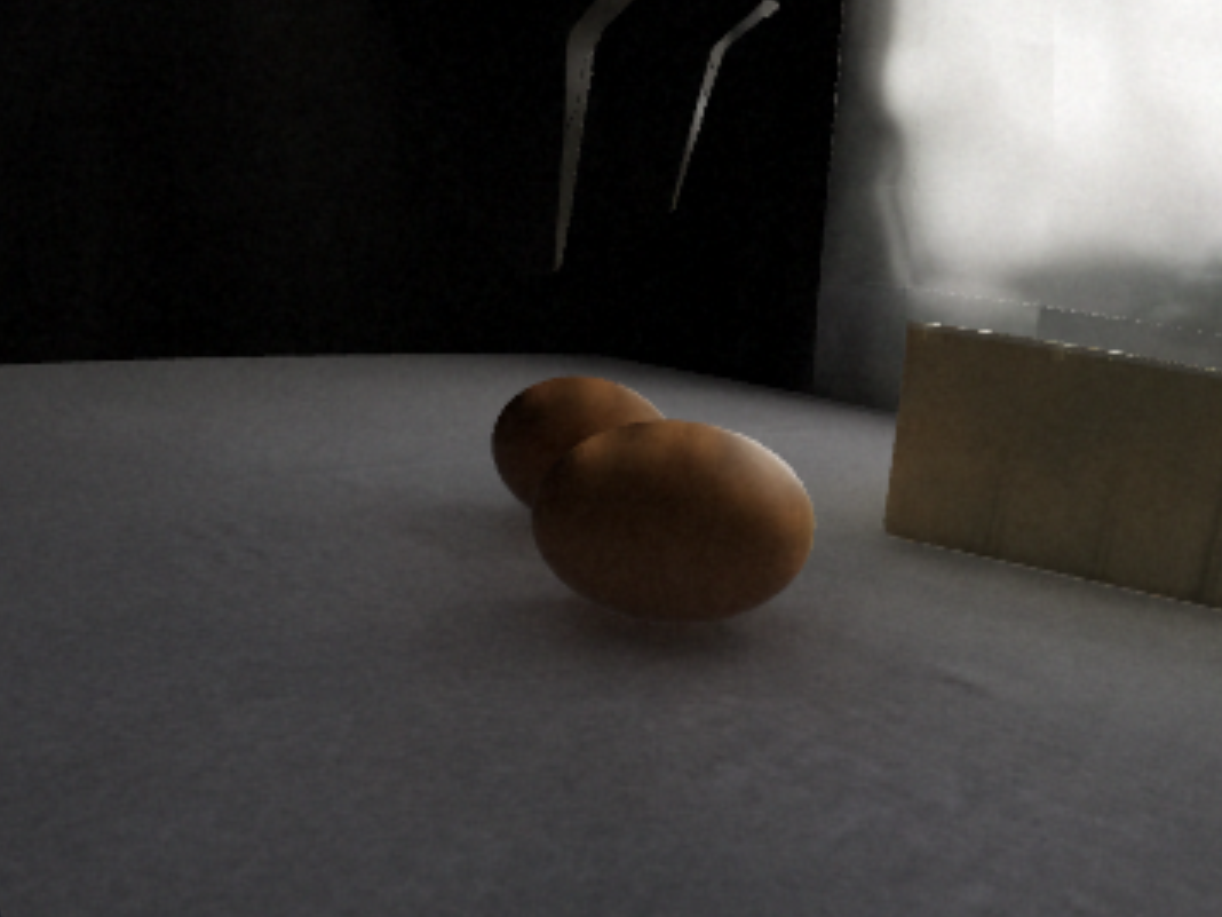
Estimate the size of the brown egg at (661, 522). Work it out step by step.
True size ≈ 5.7 cm
Edges: (532, 522), (812, 522)
Size in pixels = 812 − 532 = 280 px
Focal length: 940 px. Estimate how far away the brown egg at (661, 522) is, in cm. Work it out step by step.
Distance from the camera = focal length × true size ÷ size in pixels = 940 × 5.7 ÷ 280 = 19.1 cm
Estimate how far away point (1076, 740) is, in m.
0.16
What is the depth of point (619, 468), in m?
0.18
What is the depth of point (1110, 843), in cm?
12.1
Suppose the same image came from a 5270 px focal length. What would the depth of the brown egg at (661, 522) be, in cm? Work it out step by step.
Distance from the camera = focal length × true size ÷ size in pixels = 5270 × 5.7 ÷ 280 = 107.3 cm
